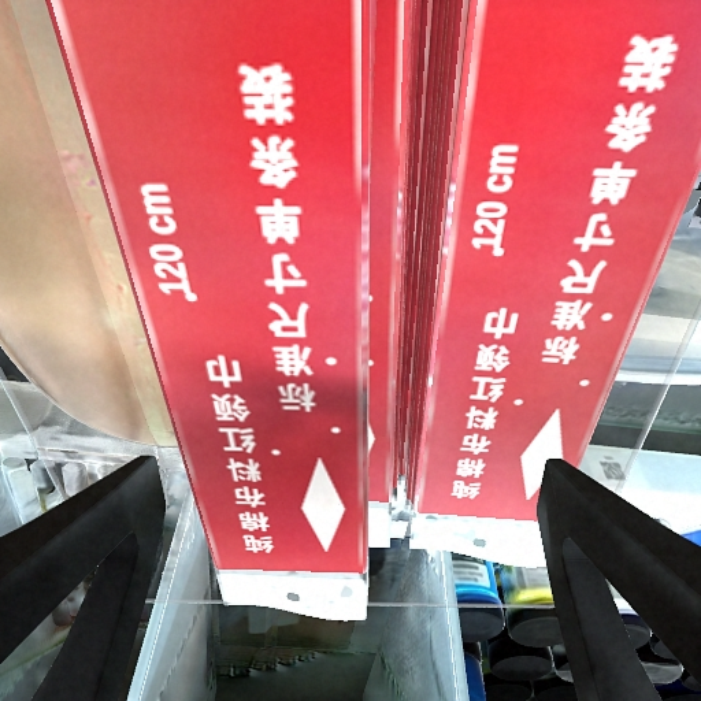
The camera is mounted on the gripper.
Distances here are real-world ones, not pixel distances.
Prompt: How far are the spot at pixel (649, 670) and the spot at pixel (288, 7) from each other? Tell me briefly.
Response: Estimated: 0.580 m.

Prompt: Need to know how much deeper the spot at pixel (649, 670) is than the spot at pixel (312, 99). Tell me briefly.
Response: About 0.382 m.

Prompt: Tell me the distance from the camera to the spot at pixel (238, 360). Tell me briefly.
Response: 0.165 m, roughly.

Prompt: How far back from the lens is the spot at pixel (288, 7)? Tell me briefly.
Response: Somewhere near 0.109 m.

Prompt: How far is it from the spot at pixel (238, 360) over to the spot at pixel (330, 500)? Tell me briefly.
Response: approx 0.067 m

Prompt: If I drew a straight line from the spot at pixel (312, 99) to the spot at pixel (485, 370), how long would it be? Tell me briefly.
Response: Best guess: 0.108 m.

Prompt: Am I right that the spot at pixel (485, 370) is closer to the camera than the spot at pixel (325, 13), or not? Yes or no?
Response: No

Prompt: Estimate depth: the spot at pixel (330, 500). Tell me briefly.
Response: Somewhere near 0.204 m.

